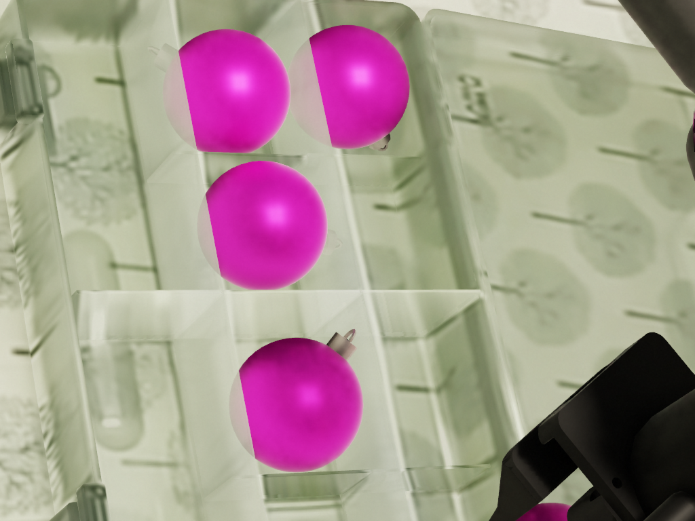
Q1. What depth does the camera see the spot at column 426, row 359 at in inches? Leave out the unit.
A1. 40.5

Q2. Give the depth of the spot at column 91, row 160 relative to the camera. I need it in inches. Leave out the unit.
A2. 38.9

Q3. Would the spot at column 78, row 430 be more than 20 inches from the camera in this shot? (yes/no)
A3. yes

